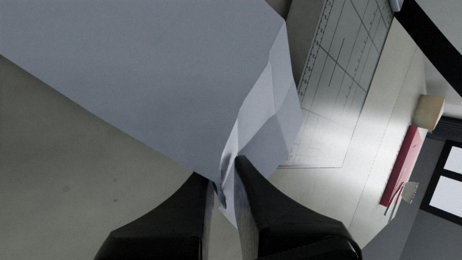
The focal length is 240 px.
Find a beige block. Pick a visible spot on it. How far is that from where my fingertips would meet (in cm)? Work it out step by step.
Where the fingertips would meet: pixel (224, 170), depth ≈ 12.2 cm
Beige block: pixel (426, 118), depth ≈ 90.7 cm
Ahead = object depth − fingertip depth = 90.7 − 12.2 = 78.5 cm
Right of the fingertips ≈ 75.0 cm
Down from the fingertips ≈ -6.5 cm
Straight-line distance = √(ahead² + right² + down²) = √(78.5² + 75.0² + (-6.5)²) = 108.8 cm
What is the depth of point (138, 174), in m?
0.145
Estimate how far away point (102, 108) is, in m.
0.071
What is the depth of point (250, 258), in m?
0.071
